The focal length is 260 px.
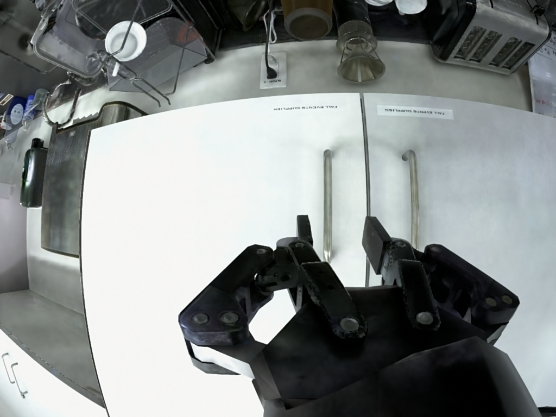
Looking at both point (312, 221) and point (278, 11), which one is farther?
point (278, 11)

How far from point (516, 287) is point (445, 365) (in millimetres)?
307

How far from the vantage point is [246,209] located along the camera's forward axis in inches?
10.70

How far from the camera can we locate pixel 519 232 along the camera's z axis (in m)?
0.211

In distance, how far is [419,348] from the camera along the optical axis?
0.065m

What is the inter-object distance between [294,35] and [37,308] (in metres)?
1.207

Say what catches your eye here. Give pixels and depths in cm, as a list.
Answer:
- black dish rack [200, 17]: 50.2 cm
- white kitchen cabinet [39, 378]: 35.0 cm

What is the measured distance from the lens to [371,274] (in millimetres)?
243

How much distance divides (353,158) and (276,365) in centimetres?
22.6

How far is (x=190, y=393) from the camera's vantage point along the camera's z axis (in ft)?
0.884

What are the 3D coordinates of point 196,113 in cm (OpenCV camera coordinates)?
(-9.9, -11.6, 29.3)

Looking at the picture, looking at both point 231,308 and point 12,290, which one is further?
point 12,290

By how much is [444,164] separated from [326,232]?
0.493 ft

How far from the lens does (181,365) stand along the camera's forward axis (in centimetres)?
27.4

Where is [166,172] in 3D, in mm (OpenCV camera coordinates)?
(-134, -43, 294)

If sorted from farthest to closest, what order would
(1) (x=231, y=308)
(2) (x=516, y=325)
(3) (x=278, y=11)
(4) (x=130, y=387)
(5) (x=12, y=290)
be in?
(5) (x=12, y=290) > (3) (x=278, y=11) > (4) (x=130, y=387) > (2) (x=516, y=325) > (1) (x=231, y=308)

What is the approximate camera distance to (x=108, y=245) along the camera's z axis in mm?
306

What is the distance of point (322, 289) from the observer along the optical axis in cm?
8.7
